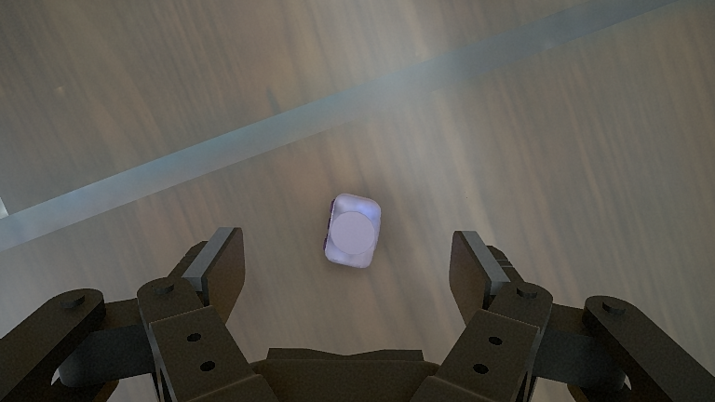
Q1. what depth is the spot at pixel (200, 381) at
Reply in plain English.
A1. Looking through the camera, the spot at pixel (200, 381) is about 2.8 in away.

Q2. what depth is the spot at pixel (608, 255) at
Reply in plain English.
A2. Looking through the camera, the spot at pixel (608, 255) is about 9.4 in away.

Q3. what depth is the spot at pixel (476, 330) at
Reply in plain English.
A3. Looking through the camera, the spot at pixel (476, 330) is about 3.3 in away.

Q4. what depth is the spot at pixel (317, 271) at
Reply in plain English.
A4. Looking through the camera, the spot at pixel (317, 271) is about 9.3 in away.

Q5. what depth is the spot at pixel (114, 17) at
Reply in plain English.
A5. Looking through the camera, the spot at pixel (114, 17) is about 8.9 in away.

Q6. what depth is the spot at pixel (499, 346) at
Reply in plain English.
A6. Looking through the camera, the spot at pixel (499, 346) is about 3.2 in away.

